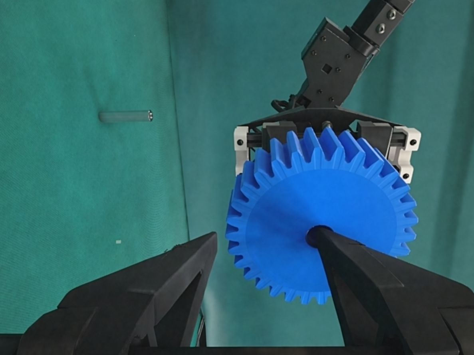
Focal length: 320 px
required lateral move for the metal cylinder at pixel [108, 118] - Left
claw tip to the spot at pixel [44, 200] distance - 19.5cm
the spot at pixel [4, 305] lateral position vs fingertips - Left: 17.3cm
the spot at pixel [118, 177] lateral displacement from the fingertips - Left: 17.4cm
hand-cam up/down offset from the gripper axis to the metal cylinder - Up: 1.0cm
the spot at pixel [4, 305] offset above or below gripper aim (wrist camera) - Down: 7.0cm
remaining stroke from the jaw tips to the metal cylinder - 19.1cm
